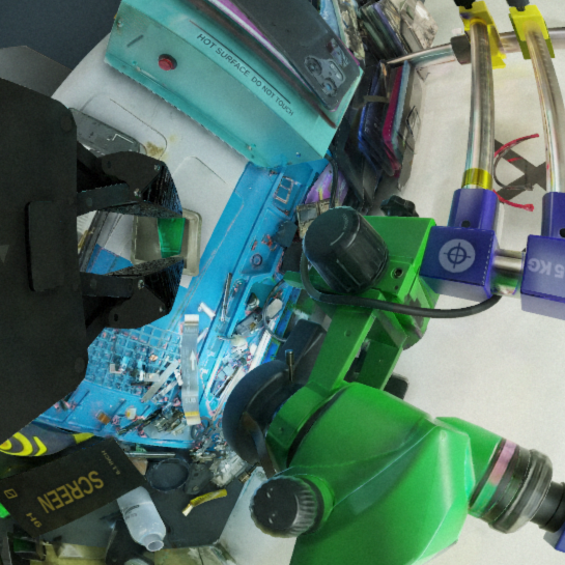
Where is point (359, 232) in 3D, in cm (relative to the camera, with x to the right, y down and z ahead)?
(4.6, -3.0, 17.4)

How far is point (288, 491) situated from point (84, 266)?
0.21 metres

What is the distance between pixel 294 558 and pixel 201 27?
1.060 ft

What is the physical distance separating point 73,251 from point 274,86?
20.2cm

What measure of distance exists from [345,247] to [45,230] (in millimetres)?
151

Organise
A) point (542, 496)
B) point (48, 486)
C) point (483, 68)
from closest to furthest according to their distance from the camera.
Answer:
1. point (542, 496)
2. point (48, 486)
3. point (483, 68)

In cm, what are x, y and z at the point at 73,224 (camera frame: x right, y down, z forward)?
(-5.7, -1.7, 6.6)

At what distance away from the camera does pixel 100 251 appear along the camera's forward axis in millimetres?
210

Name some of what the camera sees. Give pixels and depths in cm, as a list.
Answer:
- green microscope [346, 486]: 11.6 cm
- black screen protector packet [51, 505]: 15.4 cm
- green tapered block [175, 229]: 19.3 cm
- dark grey phone cover [318, 69]: 19.2 cm
- black round lid [177, 468]: 27.2 cm
- teal heating machine [218, 57]: 16.6 cm

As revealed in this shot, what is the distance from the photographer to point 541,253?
130 mm

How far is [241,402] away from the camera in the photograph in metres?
0.19

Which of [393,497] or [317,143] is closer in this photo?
[393,497]

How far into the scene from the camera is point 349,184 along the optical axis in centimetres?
37.0

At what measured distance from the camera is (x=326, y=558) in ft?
0.29

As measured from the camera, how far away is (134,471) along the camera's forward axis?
209mm

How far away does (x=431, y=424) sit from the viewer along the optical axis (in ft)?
0.40

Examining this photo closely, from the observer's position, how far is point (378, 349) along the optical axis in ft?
0.76

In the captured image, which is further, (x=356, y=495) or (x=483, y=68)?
(x=483, y=68)
